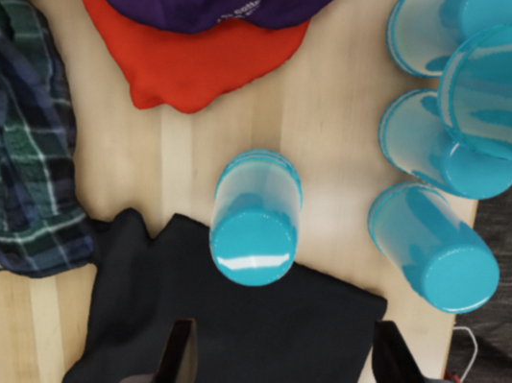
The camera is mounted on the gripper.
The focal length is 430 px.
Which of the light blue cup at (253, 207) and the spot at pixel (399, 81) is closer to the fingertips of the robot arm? the light blue cup at (253, 207)
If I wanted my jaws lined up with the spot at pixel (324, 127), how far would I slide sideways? right: 0.043 meters
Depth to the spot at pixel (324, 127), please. 0.372 meters
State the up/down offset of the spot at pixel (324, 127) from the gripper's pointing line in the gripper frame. up: 0.042 meters
